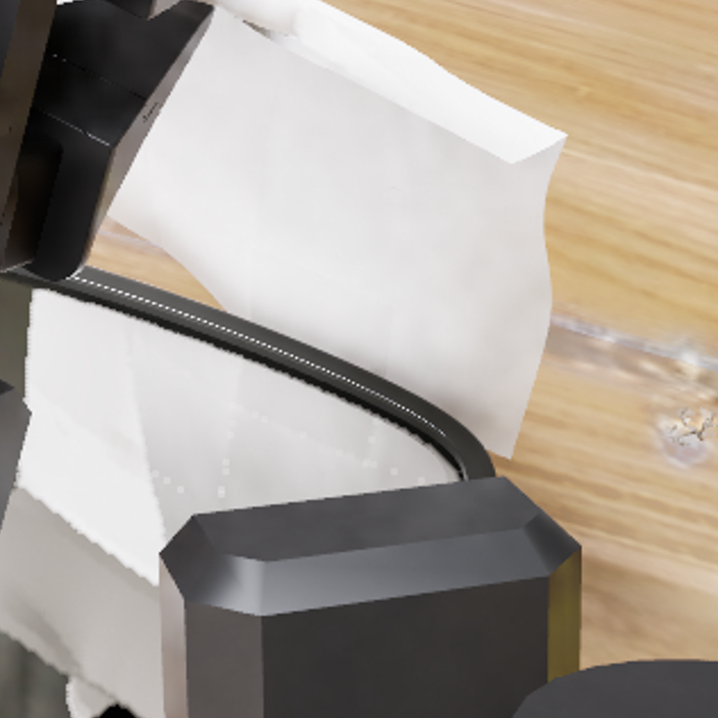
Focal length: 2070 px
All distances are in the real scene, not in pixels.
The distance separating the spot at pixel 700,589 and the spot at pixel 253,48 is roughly 19.7 cm.
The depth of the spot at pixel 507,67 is 72.7 cm.
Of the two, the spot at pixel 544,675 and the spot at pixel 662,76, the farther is the spot at pixel 662,76.
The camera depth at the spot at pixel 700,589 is 55.6 cm.
